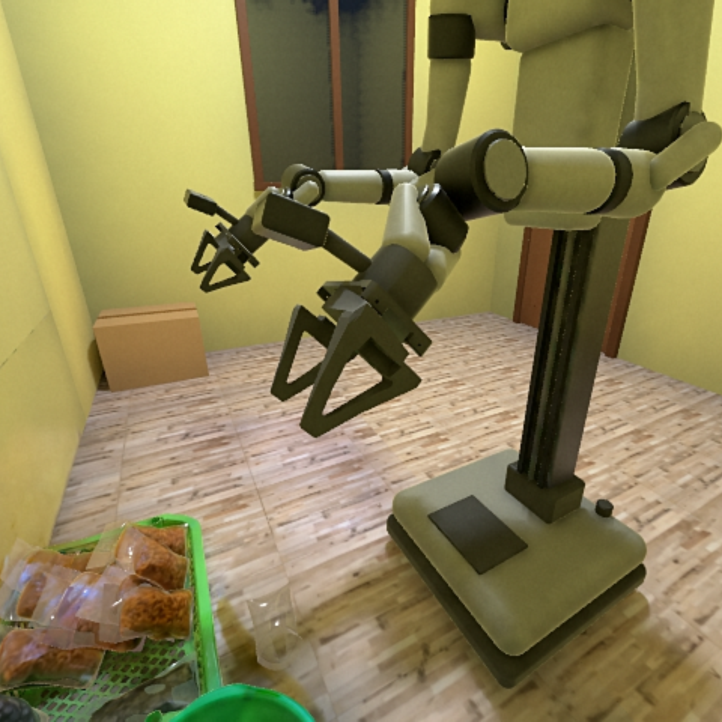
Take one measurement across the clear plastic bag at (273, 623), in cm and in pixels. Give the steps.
True span: about 17.3 cm
Edges: (266, 594), (285, 667)
Span in the image = sqrt((285 - 266)^2 + (667 - 594)^2) = 75 px
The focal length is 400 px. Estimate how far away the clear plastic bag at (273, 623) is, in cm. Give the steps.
Depth = focal length * true span / span in the image = 400 * 17.3 / 75 = 92.3 cm
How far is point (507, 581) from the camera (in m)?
0.840
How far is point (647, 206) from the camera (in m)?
0.437
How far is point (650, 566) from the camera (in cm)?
111.1
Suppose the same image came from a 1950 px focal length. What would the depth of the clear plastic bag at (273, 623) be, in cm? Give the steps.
Depth = focal length * true span / span in the image = 1950 * 17.3 / 75 = 449.8 cm
